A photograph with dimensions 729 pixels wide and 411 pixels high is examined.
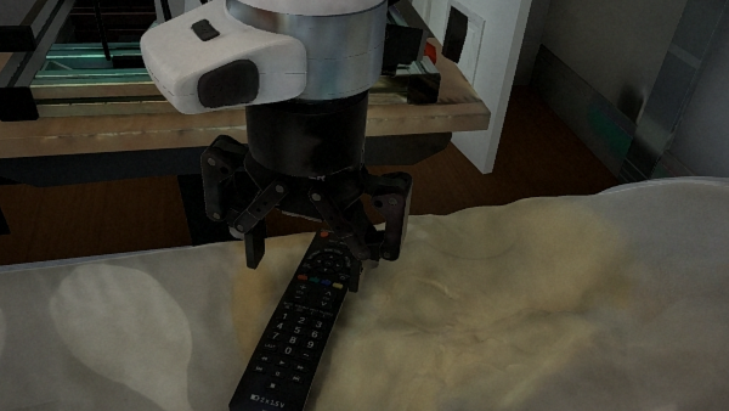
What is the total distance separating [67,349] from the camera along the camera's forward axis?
45.3 centimetres

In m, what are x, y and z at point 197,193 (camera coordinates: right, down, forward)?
(-0.213, -0.015, 0.742)

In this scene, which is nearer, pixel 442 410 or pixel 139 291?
pixel 442 410

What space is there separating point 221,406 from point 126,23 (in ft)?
2.006

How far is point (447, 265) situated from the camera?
542 mm

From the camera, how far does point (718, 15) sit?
1470 millimetres

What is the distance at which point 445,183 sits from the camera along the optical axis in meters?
1.833

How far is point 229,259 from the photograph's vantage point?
1.789 ft

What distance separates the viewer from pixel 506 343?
47.7cm

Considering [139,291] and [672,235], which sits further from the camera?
[672,235]

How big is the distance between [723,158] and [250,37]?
1.593 m

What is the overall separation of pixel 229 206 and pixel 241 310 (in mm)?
120

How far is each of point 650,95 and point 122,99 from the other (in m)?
1.562

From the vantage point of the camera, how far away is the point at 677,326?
52.2 centimetres

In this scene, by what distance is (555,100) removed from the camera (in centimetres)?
222.9

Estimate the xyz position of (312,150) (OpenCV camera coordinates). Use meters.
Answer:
(-0.030, -0.032, 0.338)

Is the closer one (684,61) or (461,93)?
(461,93)
